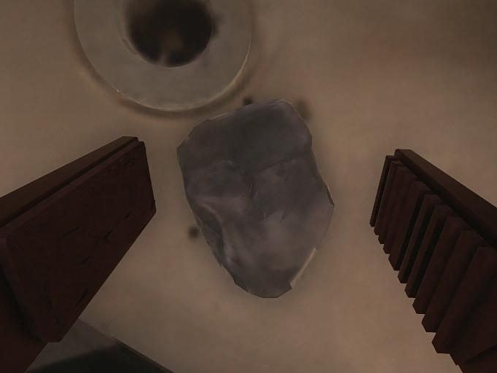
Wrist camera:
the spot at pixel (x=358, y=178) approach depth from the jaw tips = 2.3 cm.
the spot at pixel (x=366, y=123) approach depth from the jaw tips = 3.2 cm.
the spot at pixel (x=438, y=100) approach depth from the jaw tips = 3.8 cm.
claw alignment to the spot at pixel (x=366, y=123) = Right by 3.4 cm; up by 0.9 cm.
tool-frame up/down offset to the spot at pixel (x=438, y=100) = Up by 1.6 cm.
